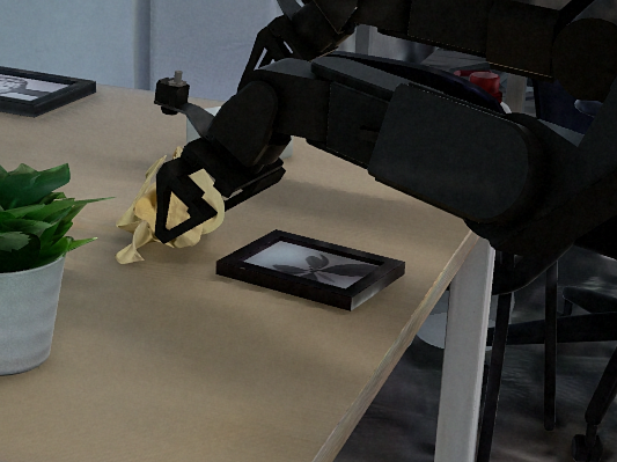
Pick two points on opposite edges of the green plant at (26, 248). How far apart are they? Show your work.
True span ≈ 15.1 cm
Endpoints: (7, 172), (51, 342)
Span in pixels = sqrt((51 - 7)^2 + (342 - 172)^2) = 176 px
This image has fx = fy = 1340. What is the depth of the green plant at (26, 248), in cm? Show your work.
Depth = focal length * true span / span in pixels = 1340 * 15.1 / 176 = 115.0 cm
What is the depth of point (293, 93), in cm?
122.3
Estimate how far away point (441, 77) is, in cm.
202.4
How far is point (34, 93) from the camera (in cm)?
190.0
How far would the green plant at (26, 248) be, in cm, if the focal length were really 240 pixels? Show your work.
Depth = focal length * true span / span in pixels = 240 * 15.1 / 176 = 20.6 cm
